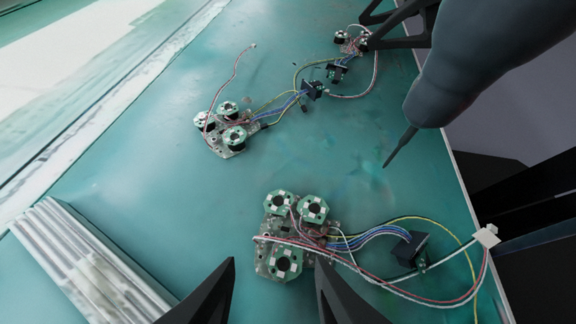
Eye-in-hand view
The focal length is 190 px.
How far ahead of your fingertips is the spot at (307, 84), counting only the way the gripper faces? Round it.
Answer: 5 in
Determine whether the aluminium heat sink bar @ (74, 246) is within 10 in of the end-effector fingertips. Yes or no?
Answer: Yes
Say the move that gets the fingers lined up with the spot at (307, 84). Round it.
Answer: 1 in right; 4 in up
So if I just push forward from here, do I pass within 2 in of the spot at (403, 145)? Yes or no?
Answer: No
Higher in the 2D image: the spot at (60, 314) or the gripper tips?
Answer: The gripper tips
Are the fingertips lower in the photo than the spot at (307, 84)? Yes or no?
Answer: Yes
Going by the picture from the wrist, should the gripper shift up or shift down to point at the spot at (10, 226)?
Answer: Up
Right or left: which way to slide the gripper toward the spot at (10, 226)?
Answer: Left
